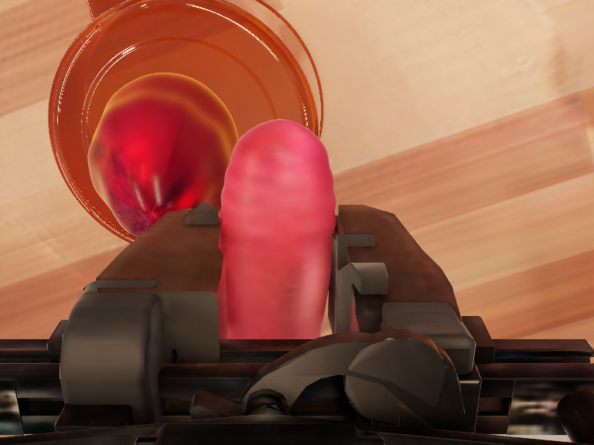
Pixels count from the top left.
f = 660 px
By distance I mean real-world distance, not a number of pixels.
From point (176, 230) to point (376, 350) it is 5 cm.
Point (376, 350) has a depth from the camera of 8 cm.
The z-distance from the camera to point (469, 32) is 21 cm.
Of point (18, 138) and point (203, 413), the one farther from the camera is point (18, 138).
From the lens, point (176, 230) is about 12 cm away.
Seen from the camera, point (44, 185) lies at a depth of 24 cm.
